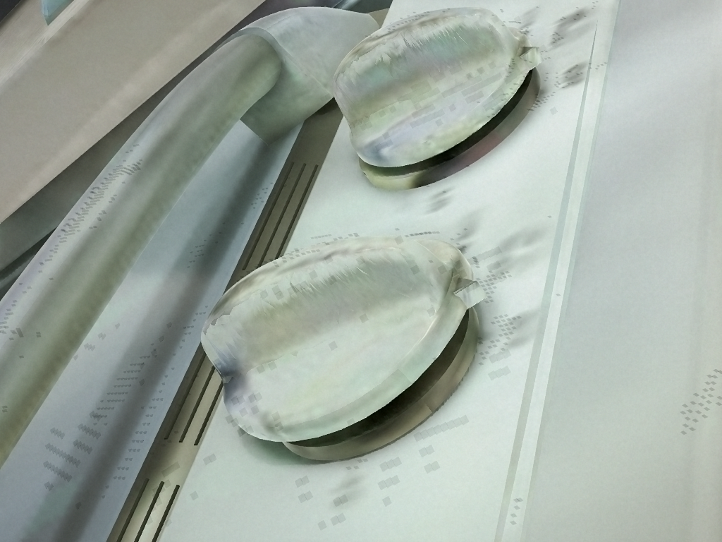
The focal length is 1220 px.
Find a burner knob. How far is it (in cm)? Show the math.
Pixel: (372, 348)
Edges: (312, 245), (389, 442)
Size in the image = √((389 - 312)² + (442 - 245)²) = 212 px
Real size ≈ 4.1 cm
Depth = focal length · real size / size in the image = 1220 · 4.1 / 212 = 23.6 cm
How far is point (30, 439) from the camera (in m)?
0.385
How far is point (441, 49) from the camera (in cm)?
30.0
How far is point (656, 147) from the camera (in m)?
0.259
